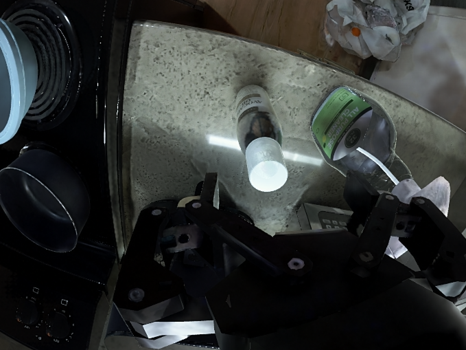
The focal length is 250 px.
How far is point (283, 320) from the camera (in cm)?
6.2
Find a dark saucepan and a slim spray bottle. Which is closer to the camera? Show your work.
Dark saucepan: at (42, 205), depth ~ 40.1 cm
Slim spray bottle: at (250, 120), depth ~ 25.8 cm
Compare the depths: 25.8 < 40.1
Closer: slim spray bottle
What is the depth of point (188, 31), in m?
0.323
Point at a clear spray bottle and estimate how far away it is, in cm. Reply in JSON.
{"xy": [360, 123], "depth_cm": 28.3}
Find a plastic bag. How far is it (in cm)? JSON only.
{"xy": [372, 23], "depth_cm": 73.3}
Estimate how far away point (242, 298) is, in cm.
6.9
